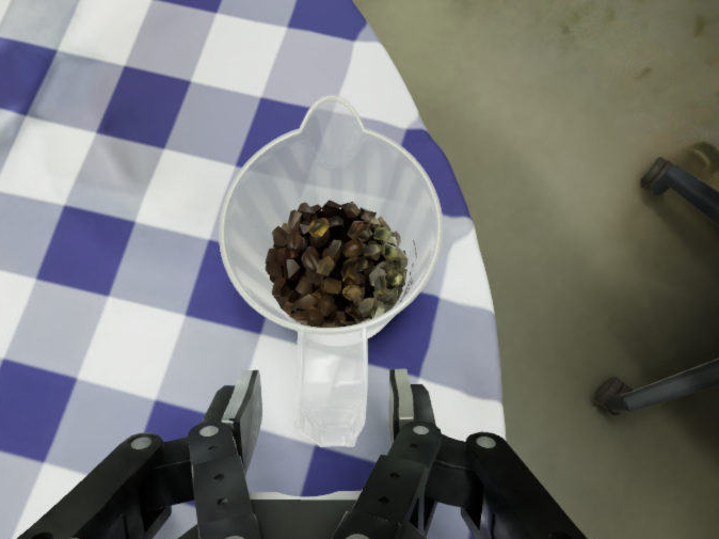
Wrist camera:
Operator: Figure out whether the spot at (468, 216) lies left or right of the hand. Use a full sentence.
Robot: Compared with the jaws, the spot at (468, 216) is off to the right.
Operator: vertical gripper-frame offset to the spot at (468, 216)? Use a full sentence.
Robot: To bring the jaws onto the spot at (468, 216) vertically in the wrist view, the gripper should travel 1.7 inches up.
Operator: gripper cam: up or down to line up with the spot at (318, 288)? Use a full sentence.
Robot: In the camera picture, the vertical way to aim at the spot at (318, 288) is up.
